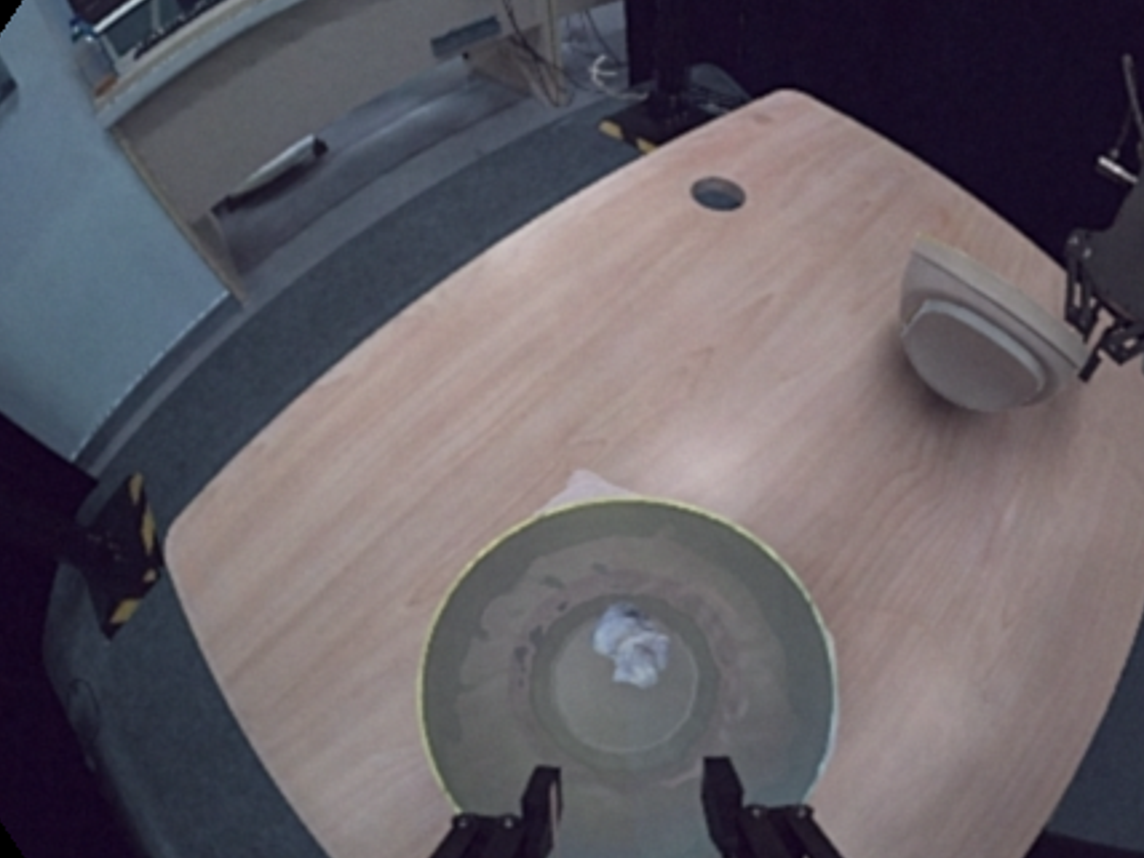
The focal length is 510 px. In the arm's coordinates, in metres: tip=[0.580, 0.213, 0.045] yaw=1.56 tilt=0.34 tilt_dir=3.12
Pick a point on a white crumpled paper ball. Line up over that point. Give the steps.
White crumpled paper ball: pixel (616, 634)
Spot straight below the gripper: (631, 726)
Offset right in the image ≈ -0.008 m
Offset up in the image ≈ 0.049 m
Image right, in the arm's axes = (cos(yaw), sin(yaw)) = (cos(1.56), sin(1.56)) = (0.011, 1.000)
Image up, in the arm's axes = (-sin(yaw), cos(yaw)) = (-1.000, 0.011)
Move = offset right × image right + offset up × image up = -0.008 × (0.011, 1.000) + 0.049 × (-1.000, 0.011) = (-0.049, -0.007) m
Goal = tip + move = (0.580, 0.213) + (-0.049, -0.007) = (0.531, 0.206) m
Length of the move = √((-0.049)² + (-0.007)²) = 0.049 m
Lined up already (within 0.02 m)? 0.049 ≥ 0.02, so no
